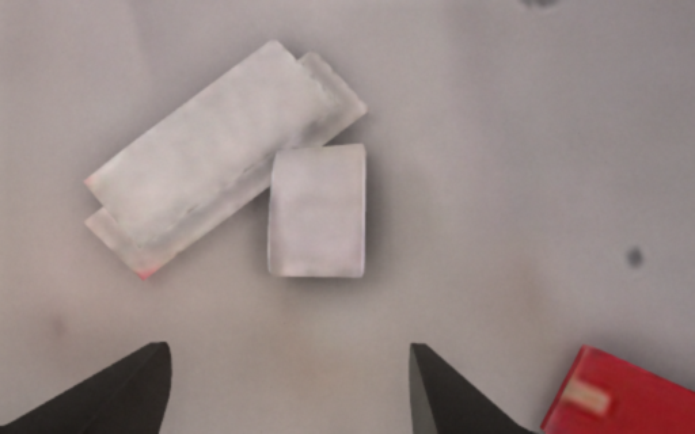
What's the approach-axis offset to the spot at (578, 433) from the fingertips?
2.0 cm.
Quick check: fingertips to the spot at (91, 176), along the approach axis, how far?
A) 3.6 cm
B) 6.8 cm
A)
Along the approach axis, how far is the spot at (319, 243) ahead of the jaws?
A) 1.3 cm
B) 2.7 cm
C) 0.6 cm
B)
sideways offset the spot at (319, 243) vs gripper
0.3 cm right.
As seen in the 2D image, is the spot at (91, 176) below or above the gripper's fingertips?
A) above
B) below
A)
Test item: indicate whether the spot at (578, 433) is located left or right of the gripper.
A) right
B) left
A)
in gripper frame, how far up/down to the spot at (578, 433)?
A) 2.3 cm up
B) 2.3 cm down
B)
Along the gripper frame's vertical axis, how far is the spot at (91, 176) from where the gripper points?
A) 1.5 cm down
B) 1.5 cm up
B)
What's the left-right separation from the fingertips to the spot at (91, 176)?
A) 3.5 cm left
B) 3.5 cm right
A)
